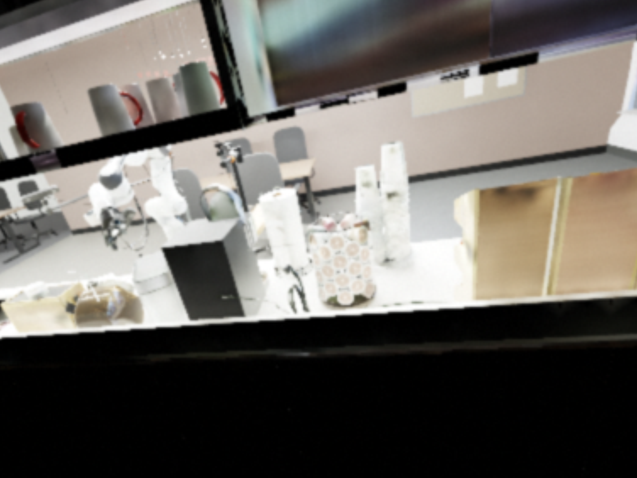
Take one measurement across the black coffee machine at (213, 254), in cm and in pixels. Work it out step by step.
True size: about 28.9 cm
Endpoints: (169, 267), (253, 244)
Size in pixels = sqrt((253 - 169)^2 + (267 - 244)^2) = 87 px
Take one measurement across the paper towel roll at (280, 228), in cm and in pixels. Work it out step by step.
True size: about 12.9 cm
Endpoints: (267, 231), (301, 225)
Size in pixels = sqrt((301 - 267)^2 + (231 - 225)^2) = 35 px
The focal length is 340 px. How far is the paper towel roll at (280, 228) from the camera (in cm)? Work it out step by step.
Distance from the camera = focal length * true size / size in pixels = 340 * 12.9 / 35 = 125.3 cm
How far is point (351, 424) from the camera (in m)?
1.092
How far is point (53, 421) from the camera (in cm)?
139.5
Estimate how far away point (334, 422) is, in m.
1.102
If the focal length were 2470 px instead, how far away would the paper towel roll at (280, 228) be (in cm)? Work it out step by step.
Distance from the camera = focal length * true size / size in pixels = 2470 * 12.9 / 35 = 910.4 cm
